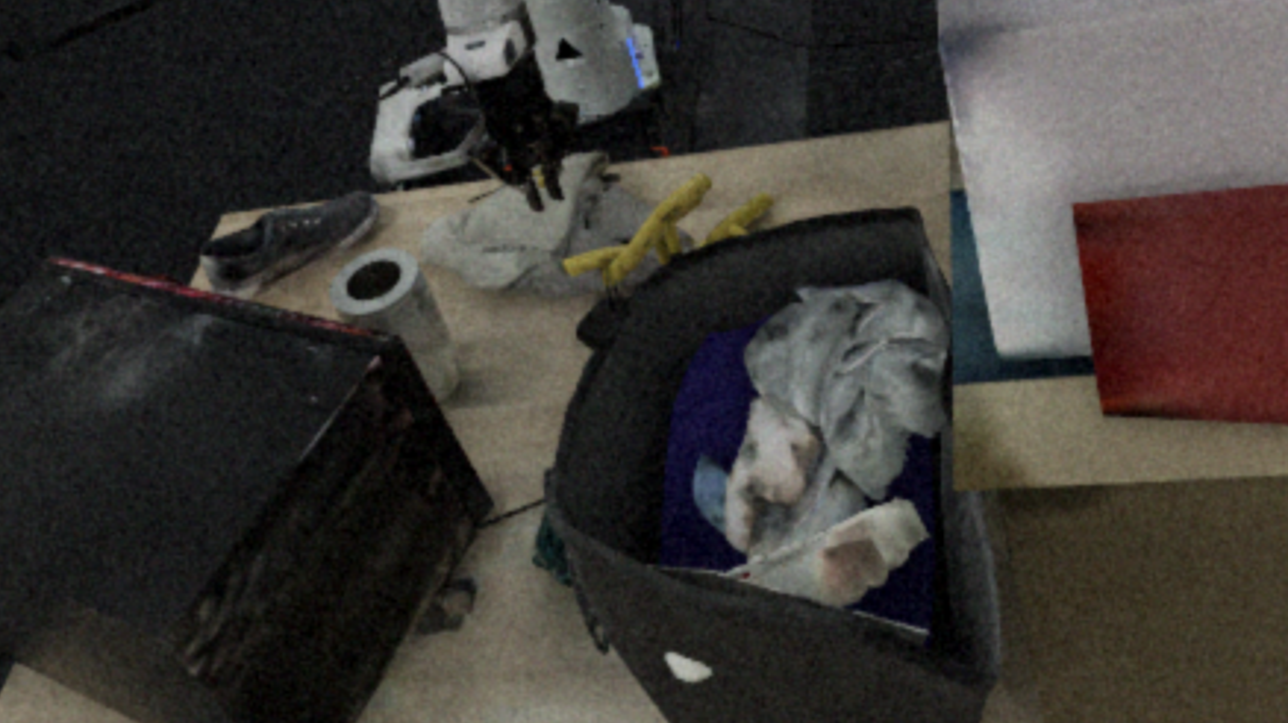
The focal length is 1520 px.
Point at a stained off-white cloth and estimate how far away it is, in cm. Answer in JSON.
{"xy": [783, 474], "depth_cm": 114.7}
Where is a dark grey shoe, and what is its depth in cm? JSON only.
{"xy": [324, 224], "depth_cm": 191.6}
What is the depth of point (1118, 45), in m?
0.83
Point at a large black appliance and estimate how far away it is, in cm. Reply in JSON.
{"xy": [145, 548], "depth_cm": 124.8}
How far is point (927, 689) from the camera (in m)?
1.02
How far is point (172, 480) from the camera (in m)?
1.29
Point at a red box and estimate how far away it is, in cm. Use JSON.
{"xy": [1174, 277], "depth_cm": 86.9}
